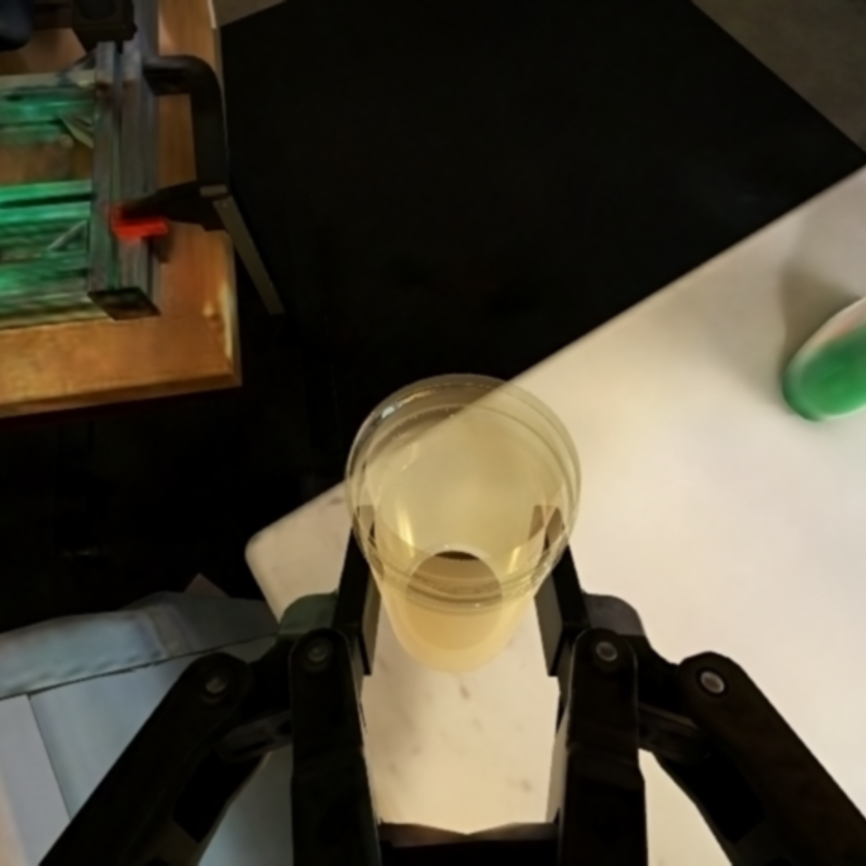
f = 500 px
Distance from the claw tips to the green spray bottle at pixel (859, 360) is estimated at 0.280 m.
